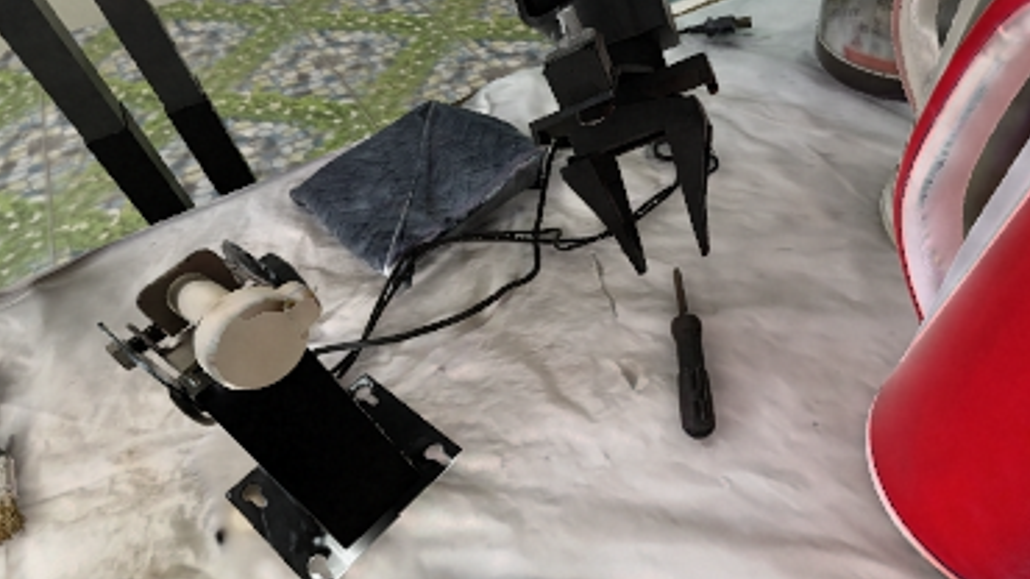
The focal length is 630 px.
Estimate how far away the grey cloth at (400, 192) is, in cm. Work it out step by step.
Physical span ≈ 17.0 cm
Opposite edges: (331, 234), (514, 125)
Span in the image = √((514 − 331)² + (234 − 125)²) = 213 px
Distance = focal length × physical span ÷ span in the image = 630 × 17.0 ÷ 213 = 50.3 cm
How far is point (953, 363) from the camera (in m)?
0.271
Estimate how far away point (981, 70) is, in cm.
25.8
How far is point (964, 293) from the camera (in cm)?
27.5
